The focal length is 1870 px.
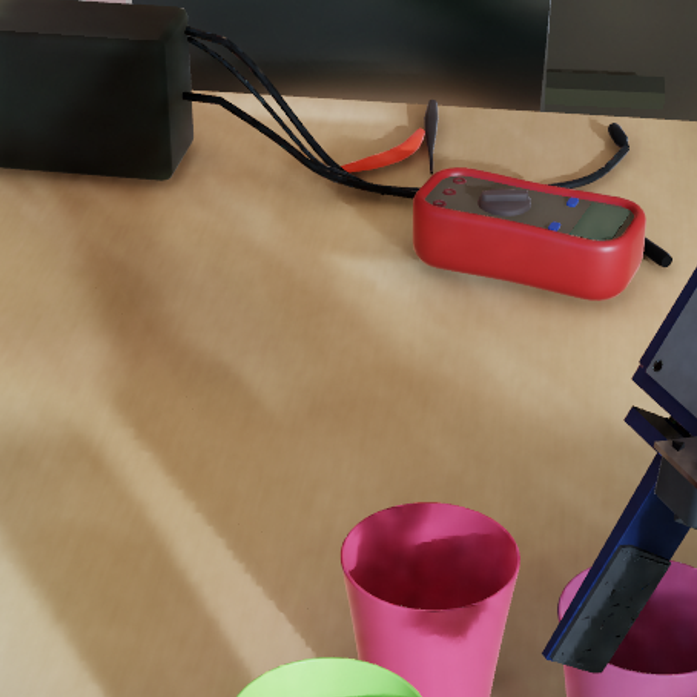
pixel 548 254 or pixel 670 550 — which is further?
pixel 548 254

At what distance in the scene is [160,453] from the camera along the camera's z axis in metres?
1.019

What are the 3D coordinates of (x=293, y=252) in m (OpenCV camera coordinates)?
(-0.035, -0.062, 1.215)

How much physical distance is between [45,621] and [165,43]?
49.2 cm

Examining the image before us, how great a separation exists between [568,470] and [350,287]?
0.760ft

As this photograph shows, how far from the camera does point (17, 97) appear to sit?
4.225 ft

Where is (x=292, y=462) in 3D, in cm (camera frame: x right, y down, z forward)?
(-3.0, 6.2, 101.1)

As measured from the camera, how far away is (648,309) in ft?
3.776

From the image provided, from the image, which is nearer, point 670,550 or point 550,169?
point 670,550

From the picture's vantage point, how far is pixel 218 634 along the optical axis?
889 millimetres

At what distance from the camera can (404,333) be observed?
1127 millimetres

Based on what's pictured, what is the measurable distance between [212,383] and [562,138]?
0.403 metres

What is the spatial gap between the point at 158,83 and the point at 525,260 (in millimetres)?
287

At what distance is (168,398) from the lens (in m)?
1.067

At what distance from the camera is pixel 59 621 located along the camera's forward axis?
89.8cm

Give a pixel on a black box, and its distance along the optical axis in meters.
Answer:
(25, 66), 1.274 meters

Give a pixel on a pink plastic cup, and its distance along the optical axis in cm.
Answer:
(458, 556), 83.9 cm

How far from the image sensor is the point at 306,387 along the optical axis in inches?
42.36

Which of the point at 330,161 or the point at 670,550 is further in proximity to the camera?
the point at 330,161
